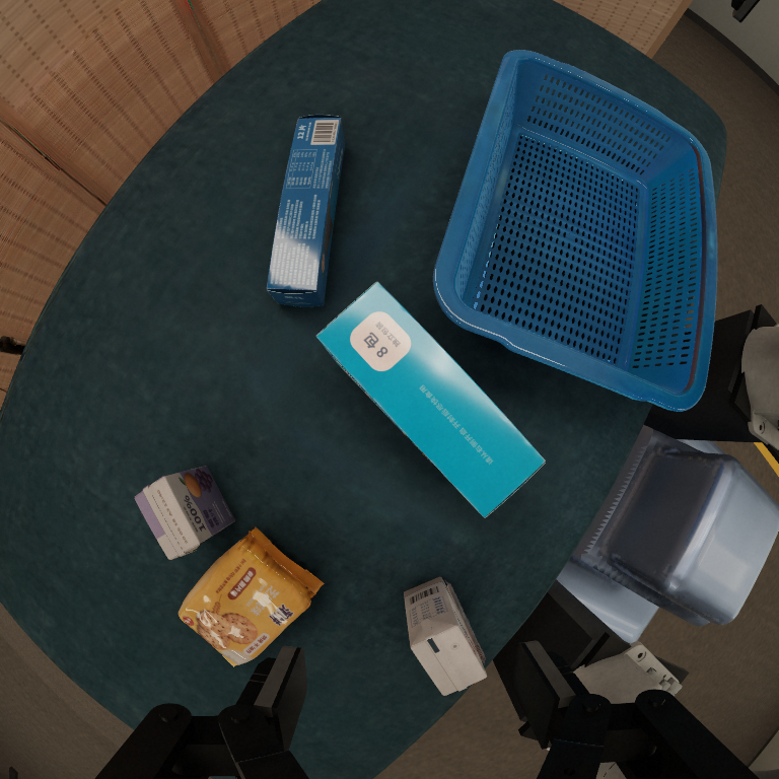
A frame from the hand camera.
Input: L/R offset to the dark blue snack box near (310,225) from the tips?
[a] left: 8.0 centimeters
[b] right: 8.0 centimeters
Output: [a] left: 8.0 centimeters
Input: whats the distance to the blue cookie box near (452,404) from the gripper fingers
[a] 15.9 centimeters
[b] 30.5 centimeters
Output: [a] 15.9 centimeters
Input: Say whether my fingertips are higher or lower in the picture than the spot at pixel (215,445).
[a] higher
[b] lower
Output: [b] lower
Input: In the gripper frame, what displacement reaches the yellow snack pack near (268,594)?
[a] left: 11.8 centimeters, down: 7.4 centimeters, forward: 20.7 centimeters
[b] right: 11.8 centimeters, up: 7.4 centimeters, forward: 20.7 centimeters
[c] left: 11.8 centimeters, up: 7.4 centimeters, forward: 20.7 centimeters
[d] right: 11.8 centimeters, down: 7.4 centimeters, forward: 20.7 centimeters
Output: [a] left: 11.8 centimeters, down: 7.4 centimeters, forward: 20.7 centimeters
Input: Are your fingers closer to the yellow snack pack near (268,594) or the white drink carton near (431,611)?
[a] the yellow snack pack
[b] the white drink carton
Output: [b] the white drink carton
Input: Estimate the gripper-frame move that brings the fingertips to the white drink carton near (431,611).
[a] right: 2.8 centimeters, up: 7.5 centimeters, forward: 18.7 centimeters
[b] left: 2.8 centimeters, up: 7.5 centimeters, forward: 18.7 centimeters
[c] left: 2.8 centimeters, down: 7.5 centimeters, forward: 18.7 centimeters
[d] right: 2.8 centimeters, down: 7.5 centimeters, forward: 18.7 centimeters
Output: [d] right: 2.8 centimeters, down: 7.5 centimeters, forward: 18.7 centimeters
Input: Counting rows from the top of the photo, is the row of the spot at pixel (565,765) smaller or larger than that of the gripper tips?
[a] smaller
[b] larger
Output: [b] larger
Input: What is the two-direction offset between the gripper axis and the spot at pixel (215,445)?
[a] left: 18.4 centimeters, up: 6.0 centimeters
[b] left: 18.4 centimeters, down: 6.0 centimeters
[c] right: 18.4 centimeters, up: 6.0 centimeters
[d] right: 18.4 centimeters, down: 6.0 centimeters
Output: [a] left: 18.4 centimeters, up: 6.0 centimeters
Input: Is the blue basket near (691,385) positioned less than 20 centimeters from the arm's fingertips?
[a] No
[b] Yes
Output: [a] No
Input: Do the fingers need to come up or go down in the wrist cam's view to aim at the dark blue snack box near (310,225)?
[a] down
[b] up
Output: [b] up
